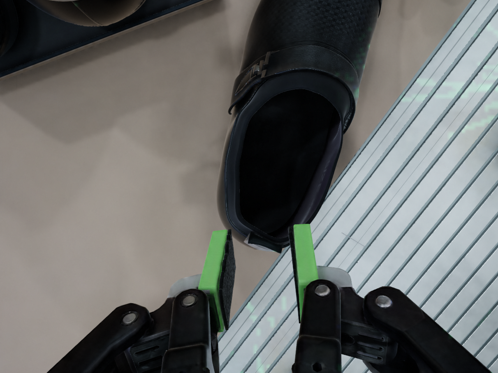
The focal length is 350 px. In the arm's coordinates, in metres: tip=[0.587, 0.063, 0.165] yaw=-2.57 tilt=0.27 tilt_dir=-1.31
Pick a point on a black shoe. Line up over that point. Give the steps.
Black shoe: pixel (313, 104)
Spot straight below the gripper: (255, 186)
Error right in the image ≈ 0.051 m
Error up in the image ≈ 0.063 m
Image right, in the arm's axes = (cos(yaw), sin(yaw)) = (cos(-2.57), sin(-2.57)) = (-0.841, -0.541)
Image up, in the arm's axes = (-sin(yaw), cos(yaw)) = (0.541, -0.841)
Move = error right * image right + error up * image up = 0.051 * (-0.841, -0.541) + 0.063 * (0.541, -0.841) = (-0.009, -0.081) m
Goal = tip + move = (0.587, 0.063) + (-0.009, -0.081) = (0.578, -0.018) m
Length of the move = sqrt((-0.009)^2 + (-0.081)^2) = 0.081 m
Lined up already (within 0.02 m)? 0.081 >= 0.02, so no
